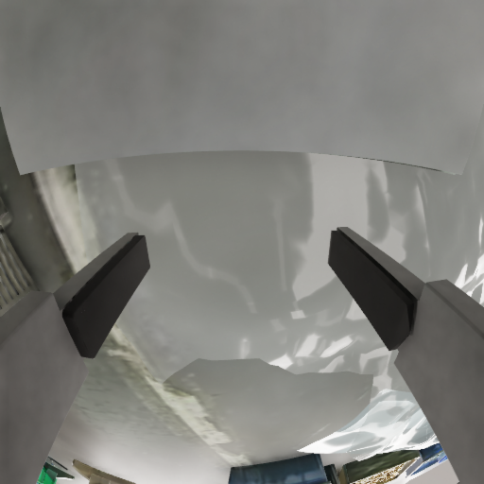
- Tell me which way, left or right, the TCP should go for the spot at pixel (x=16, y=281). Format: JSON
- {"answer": "left"}
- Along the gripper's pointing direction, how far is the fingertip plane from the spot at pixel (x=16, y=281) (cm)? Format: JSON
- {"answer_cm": 3.7}
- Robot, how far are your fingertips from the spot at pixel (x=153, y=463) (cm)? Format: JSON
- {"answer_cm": 40.8}
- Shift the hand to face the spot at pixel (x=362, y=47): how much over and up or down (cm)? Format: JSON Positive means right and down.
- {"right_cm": 4.7, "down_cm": -7.6}
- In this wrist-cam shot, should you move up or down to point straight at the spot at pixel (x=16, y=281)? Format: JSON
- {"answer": "down"}
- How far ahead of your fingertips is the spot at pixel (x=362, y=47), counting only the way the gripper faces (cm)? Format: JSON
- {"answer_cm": 1.0}
